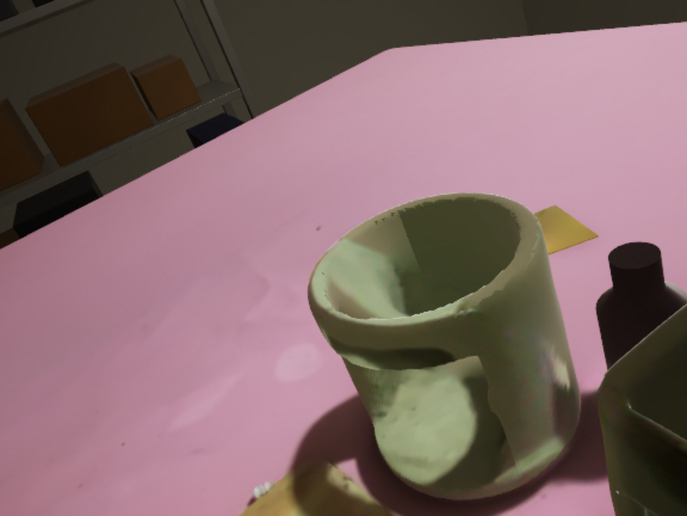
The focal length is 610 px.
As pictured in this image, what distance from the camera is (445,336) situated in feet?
0.539

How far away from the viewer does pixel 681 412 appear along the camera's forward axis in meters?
0.132

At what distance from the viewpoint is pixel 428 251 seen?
0.776 feet

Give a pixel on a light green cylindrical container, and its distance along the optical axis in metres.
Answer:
[445,311], 0.165 metres

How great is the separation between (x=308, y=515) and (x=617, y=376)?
0.427 feet

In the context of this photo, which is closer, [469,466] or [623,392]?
[623,392]

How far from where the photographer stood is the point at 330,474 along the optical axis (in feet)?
0.738

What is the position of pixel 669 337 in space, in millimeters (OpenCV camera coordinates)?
(67, 16, 126)

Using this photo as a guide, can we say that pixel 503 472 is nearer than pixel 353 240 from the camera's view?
Yes

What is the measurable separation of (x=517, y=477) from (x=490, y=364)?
0.045m

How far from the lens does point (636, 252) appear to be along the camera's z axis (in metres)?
0.176

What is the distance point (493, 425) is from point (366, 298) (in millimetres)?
64

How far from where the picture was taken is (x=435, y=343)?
0.542 feet

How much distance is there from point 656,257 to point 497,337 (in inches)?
1.99

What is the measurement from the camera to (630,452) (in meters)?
0.113

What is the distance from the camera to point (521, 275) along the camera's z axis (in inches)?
6.68

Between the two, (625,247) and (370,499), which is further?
(370,499)

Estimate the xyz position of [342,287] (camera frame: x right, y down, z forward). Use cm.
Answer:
(0.0, 1.0, 21.9)
